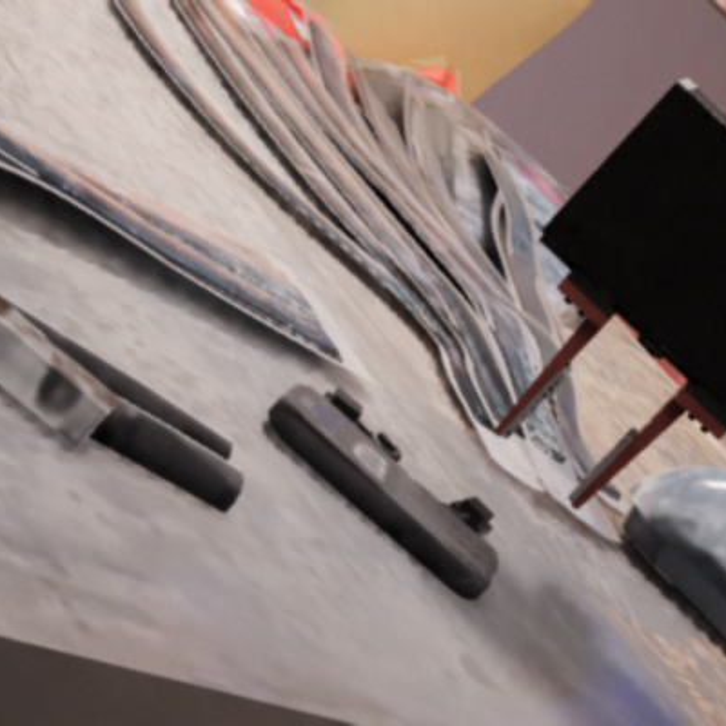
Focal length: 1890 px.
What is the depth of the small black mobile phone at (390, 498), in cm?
75.1
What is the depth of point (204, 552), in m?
0.61
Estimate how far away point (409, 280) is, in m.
1.12
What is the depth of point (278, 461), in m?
0.73
